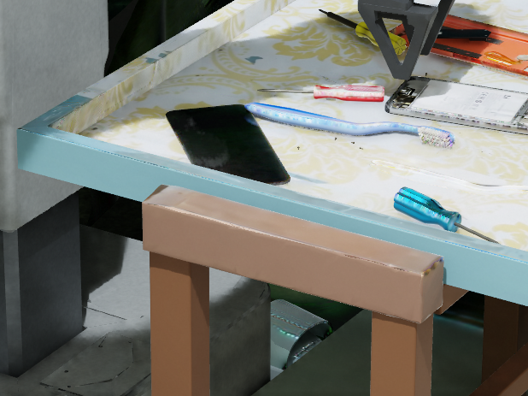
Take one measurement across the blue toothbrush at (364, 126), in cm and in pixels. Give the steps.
Actual span ≈ 18.3 cm
Opposite edges: (249, 111), (454, 139)
Apparent span = √((454 − 249)² + (139 − 111)²) = 207 px
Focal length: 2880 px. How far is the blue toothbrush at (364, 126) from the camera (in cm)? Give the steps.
Depth = focal length × actual span ÷ apparent span = 2880 × 18.3 ÷ 207 = 254.6 cm
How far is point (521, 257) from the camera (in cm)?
221.6
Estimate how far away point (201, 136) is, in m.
2.449
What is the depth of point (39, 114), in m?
2.754
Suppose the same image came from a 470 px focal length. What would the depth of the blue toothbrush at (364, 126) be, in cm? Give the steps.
Depth = focal length × actual span ÷ apparent span = 470 × 18.3 ÷ 207 = 41.6 cm
